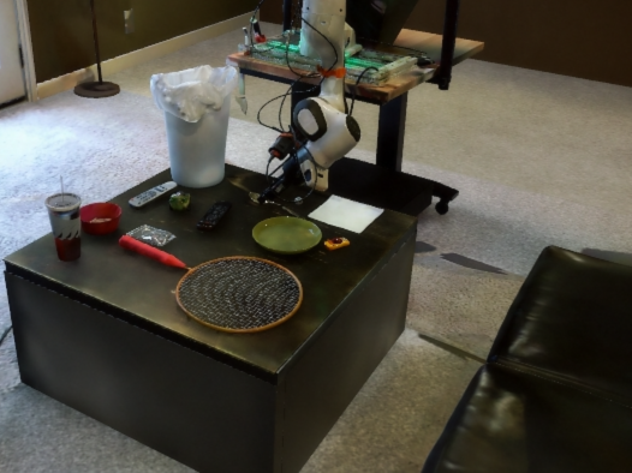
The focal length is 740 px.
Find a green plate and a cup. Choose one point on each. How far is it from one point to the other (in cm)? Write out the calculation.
Green plate: at (276, 239), depth ≈ 197.1 cm
Cup: at (59, 208), depth ≈ 175.4 cm
Difference in the image plane ≈ 51.6 cm
Depth difference = 197.1 − 175.4 = 21.7 cm
Straight-line distance = √(difference in the image plane² + depth difference²) = √(51.6² + 21.7²) = 56.0 cm
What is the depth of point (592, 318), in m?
1.73
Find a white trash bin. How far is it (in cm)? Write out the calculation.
Location: (200, 171)
Edges: (168, 145), (226, 138)
Size in pixels = √((226 − 168)² + (145 − 138)²) = 58 px
Real size ≈ 17.4 cm
Depth = focal length × real size / size in pixels = 740 × 17.4 / 58 = 222.0 cm
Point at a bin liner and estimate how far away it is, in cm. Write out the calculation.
Location: (179, 94)
Edges: (155, 102), (236, 86)
Size in pixels = √((236 − 155)² + (102 − 86)²) = 83 px
Real size ≈ 23.8 cm
Depth = focal length × real size / size in pixels = 740 × 23.8 / 83 = 212.2 cm
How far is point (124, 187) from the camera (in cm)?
308.1
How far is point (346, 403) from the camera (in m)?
1.97
